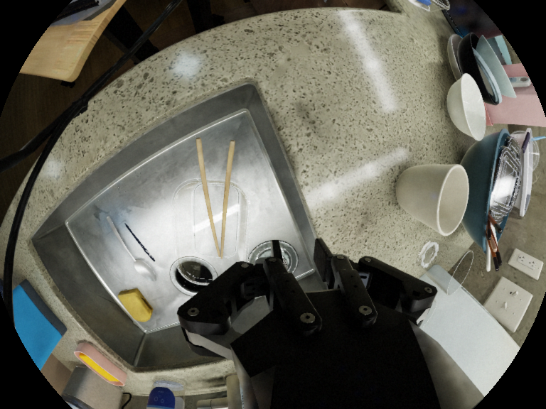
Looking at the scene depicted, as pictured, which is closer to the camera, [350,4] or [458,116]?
[458,116]

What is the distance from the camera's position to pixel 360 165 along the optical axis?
235 mm

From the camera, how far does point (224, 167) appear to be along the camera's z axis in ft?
1.173

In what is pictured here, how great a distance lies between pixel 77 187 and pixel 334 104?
0.372m

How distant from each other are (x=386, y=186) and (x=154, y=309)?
58.6 centimetres

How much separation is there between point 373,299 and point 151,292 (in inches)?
19.41

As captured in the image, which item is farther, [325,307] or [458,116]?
[458,116]

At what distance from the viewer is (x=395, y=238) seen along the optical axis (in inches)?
10.96

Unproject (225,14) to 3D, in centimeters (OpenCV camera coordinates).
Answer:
(-29.0, -115.1, 77.3)

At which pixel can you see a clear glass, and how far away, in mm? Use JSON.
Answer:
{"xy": [443, 273], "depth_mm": 225}

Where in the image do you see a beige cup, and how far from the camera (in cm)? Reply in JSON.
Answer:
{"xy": [445, 198], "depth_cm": 21.5}

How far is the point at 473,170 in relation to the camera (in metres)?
0.213

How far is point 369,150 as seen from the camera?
232 mm

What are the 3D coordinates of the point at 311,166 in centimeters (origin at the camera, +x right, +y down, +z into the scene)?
(4.5, -4.4, 22.3)

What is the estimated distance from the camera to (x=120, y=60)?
7.4 centimetres

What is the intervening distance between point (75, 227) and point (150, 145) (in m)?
0.339

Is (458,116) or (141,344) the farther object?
(141,344)

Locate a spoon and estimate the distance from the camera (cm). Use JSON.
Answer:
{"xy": [143, 266], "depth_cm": 37.6}

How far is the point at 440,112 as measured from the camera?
24.2cm

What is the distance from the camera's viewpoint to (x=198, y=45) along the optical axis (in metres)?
0.164
